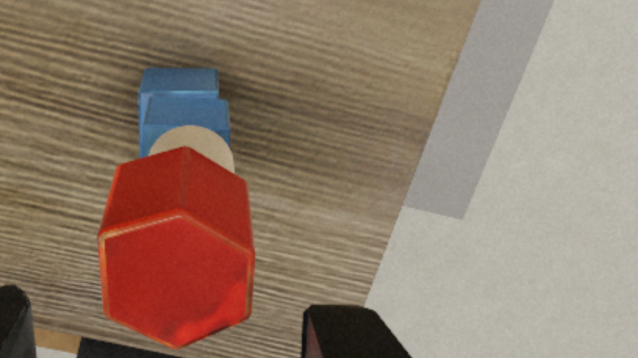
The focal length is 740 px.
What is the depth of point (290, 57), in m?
0.296
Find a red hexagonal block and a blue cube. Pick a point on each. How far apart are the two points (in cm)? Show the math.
Red hexagonal block: at (189, 258), depth ≈ 17.8 cm
Blue cube: at (208, 118), depth ≈ 25.2 cm
Offset in the image plane ≈ 3.2 cm
Depth offset = 25.2 − 17.8 = 7.4 cm
Total distance = √(offset in the image plane² + depth offset²) = √(3.2² + 7.4²) = 8.1 cm
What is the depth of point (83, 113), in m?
0.304
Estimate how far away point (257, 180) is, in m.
0.315
